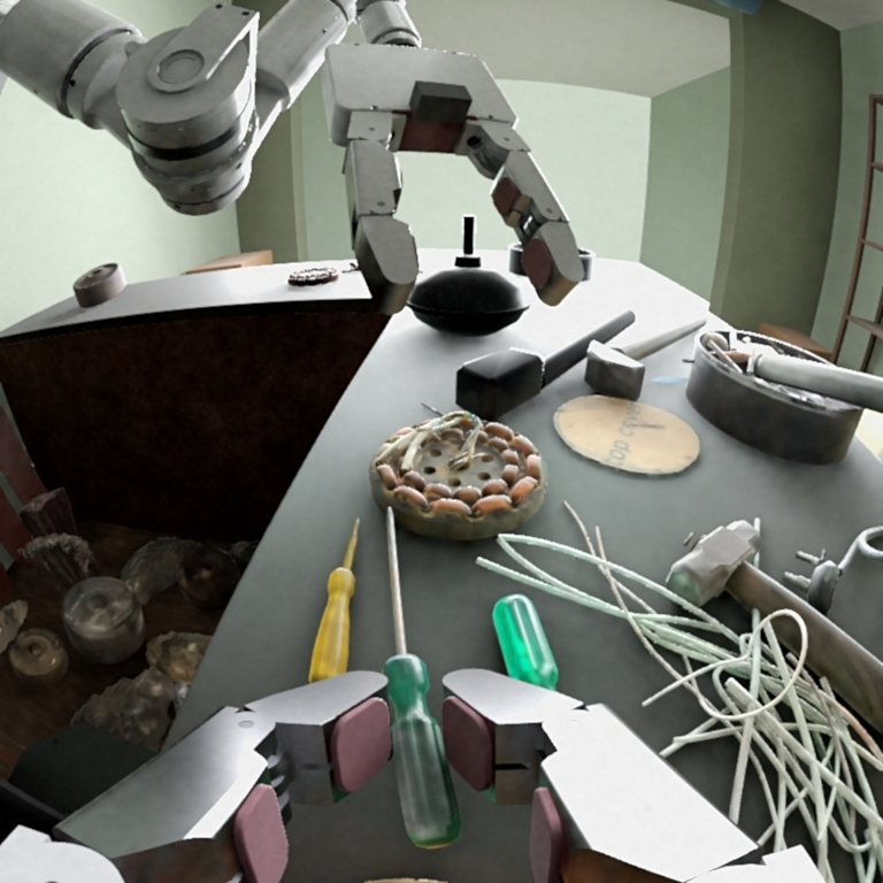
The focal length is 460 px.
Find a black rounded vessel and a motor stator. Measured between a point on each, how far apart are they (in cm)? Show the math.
Black rounded vessel: at (467, 296), depth ≈ 58.8 cm
Motor stator: at (422, 474), depth ≈ 32.7 cm
Gap in the image plane ≈ 22.3 cm
Depth gap = 58.8 - 32.7 = 26.1 cm
Straight-line distance = √(gap in the image plane² + depth gap²) = √(22.3² + 26.1²) = 34.3 cm
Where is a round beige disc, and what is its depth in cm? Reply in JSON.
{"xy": [622, 425], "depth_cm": 42.6}
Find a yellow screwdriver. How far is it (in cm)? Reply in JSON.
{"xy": [331, 635], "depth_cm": 21.5}
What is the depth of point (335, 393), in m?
1.022
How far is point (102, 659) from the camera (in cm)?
84.4
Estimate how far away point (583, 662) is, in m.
0.215
